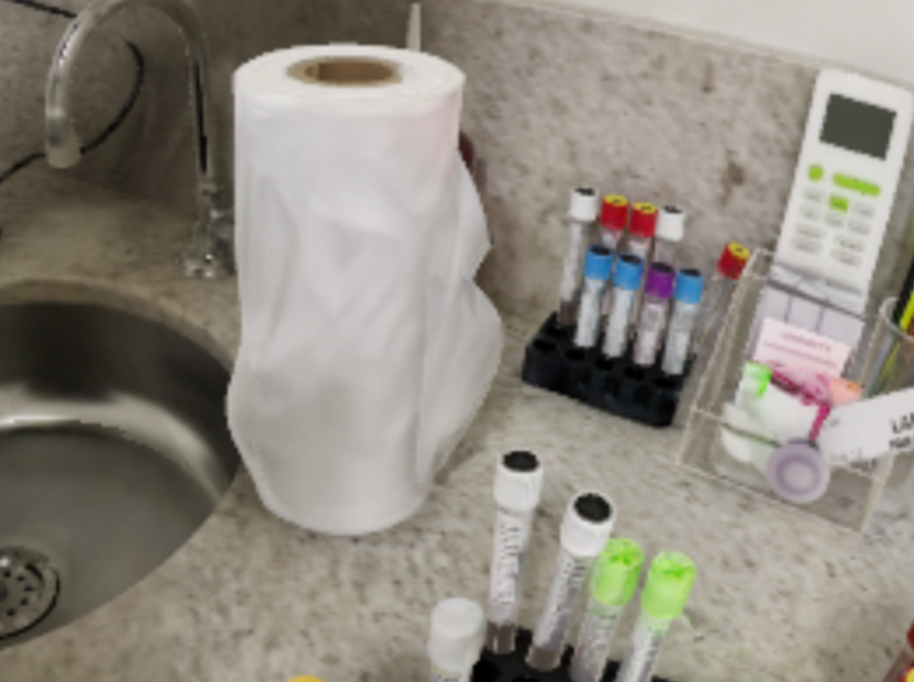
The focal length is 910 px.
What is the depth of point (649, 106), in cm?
47.7
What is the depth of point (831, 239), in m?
0.43
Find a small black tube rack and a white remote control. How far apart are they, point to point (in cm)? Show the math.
Small black tube rack: at (646, 382), depth ≈ 48.8 cm
White remote control: at (866, 138), depth ≈ 40.0 cm
Offset in the image plane ≈ 15.7 cm
Depth offset = 48.8 - 40.0 = 8.8 cm
Straight-line distance = sqrt(offset in the image plane^2 + depth offset^2) = sqrt(15.7^2 + 8.8^2) = 18.0 cm
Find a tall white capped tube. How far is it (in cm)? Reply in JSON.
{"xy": [579, 536], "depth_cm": 27.8}
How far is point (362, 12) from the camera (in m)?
0.55
